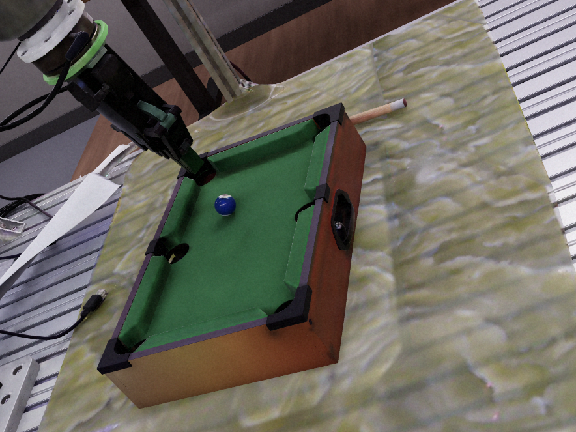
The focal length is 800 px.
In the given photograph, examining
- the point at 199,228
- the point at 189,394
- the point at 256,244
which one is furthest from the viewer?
the point at 199,228

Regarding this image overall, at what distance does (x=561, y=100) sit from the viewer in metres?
0.874

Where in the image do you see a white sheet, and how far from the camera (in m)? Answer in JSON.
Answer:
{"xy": [67, 219], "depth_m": 1.185}

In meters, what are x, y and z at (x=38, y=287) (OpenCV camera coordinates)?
(-0.358, 0.102, 1.175)

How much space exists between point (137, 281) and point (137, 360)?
129 mm

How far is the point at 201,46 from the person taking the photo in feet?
4.054

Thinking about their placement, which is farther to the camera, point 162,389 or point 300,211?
point 300,211

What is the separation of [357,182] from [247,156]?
0.513 feet

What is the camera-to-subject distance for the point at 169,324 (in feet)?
2.742

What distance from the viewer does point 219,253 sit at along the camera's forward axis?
0.891 meters

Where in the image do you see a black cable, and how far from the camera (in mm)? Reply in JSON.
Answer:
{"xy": [91, 303], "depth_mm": 1040}

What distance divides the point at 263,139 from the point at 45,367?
0.388 metres

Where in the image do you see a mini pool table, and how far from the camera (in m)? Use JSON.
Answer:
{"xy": [288, 277], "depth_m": 0.762}

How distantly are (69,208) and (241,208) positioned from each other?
14.93 inches

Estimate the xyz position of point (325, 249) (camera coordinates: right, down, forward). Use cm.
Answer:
(3.7, 3.3, 80.0)

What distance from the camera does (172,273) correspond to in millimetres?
909

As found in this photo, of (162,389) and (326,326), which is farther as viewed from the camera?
(162,389)

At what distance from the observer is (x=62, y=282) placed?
114.8cm

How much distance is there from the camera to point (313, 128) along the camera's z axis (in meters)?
0.983

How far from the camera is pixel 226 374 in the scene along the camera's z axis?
78.4cm

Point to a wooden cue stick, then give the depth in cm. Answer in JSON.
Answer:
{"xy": [380, 111], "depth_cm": 103.7}
